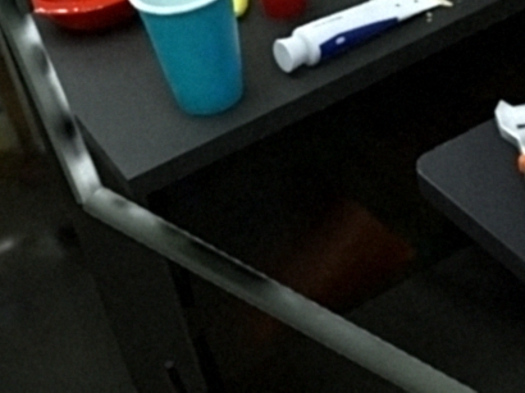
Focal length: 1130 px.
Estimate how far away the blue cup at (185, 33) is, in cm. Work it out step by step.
Real size ≈ 7.7 cm
Edge pixels: (149, 36), (236, 31)
Size in pixels = √((236 − 149)² + (36 − 31)²) = 87 px
Depth = focal length × real size / size in pixels = 1130 × 7.7 / 87 = 100.0 cm
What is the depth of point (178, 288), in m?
1.089
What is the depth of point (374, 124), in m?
1.115
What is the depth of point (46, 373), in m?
1.837
